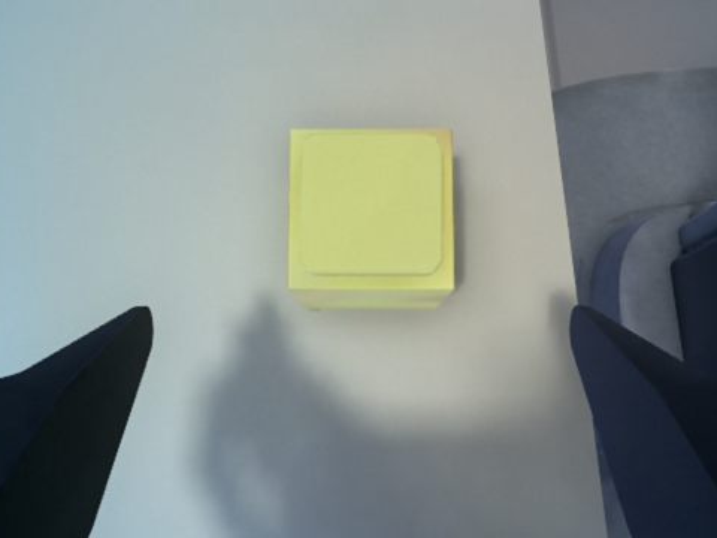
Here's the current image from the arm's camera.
Farther one, the yellow square brick at (x=341, y=180) or the spot at (x=675, y=492)? Answer in JSON. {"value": "yellow square brick at (x=341, y=180)"}
how far is it the yellow square brick at (x=341, y=180) to the spot at (x=675, y=492)
Measure in centimeters. Answer in JSON. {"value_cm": 8.2}
From where this photo was taken, how far away is the spot at (x=48, y=429) (centimeters)? Answer in JSON. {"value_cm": 7.9}
Along the viewing direction, how far away is the spot at (x=427, y=238) (centimeters)? Answer in JSON. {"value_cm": 13.7}
